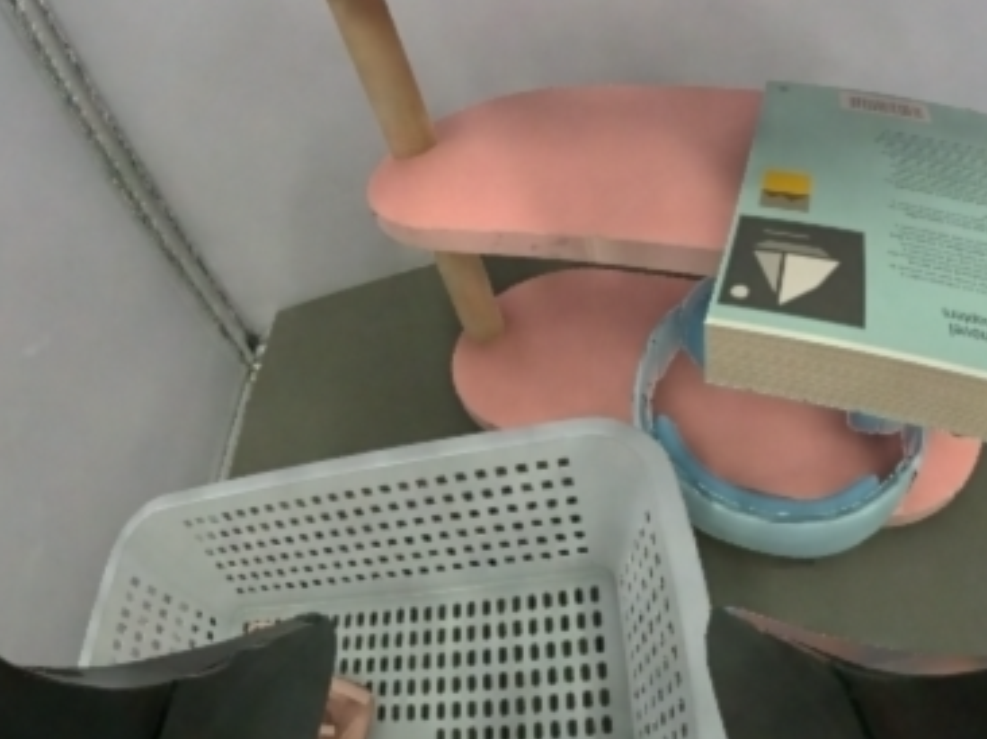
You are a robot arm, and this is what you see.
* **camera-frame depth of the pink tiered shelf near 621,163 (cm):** 27.5
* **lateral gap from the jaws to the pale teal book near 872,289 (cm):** 10.8 right
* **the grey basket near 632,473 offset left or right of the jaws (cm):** 6.0 right
